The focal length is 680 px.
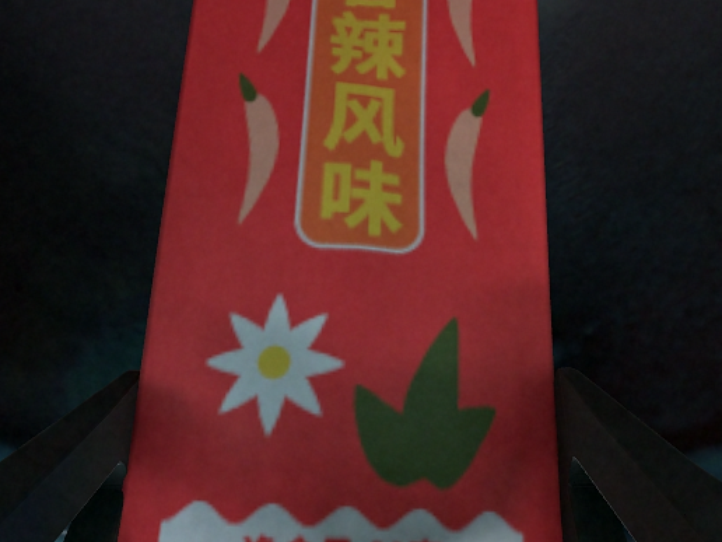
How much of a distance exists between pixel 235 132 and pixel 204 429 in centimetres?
5.1

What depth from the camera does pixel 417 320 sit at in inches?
4.28

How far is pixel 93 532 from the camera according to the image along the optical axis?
0.329 ft

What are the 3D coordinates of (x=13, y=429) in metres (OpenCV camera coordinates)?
(-0.076, 0.035, 0.151)

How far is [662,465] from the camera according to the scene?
79 mm

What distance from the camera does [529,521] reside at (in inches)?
4.16

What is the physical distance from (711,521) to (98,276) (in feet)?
0.525

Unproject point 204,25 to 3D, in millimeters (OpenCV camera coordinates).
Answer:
(-29, -46, 128)

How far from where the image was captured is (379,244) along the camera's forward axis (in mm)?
112

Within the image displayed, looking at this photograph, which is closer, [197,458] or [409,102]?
[197,458]

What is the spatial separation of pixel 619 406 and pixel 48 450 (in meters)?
0.075

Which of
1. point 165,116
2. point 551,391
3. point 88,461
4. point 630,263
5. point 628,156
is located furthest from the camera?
point 165,116

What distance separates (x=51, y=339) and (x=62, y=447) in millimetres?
91

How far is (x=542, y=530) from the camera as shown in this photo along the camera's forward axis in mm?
106

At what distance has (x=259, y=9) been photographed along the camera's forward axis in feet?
0.420

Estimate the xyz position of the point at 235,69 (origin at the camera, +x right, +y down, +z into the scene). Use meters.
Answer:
(-0.023, -0.037, 0.125)

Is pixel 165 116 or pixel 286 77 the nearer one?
pixel 286 77

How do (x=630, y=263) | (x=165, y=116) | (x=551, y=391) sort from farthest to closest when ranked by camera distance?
(x=165, y=116) > (x=630, y=263) > (x=551, y=391)

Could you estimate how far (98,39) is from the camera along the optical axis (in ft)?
0.743

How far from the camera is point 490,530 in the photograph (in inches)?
4.07

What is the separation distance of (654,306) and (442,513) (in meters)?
0.097

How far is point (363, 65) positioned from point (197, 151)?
0.110ft

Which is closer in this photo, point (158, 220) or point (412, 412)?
point (412, 412)
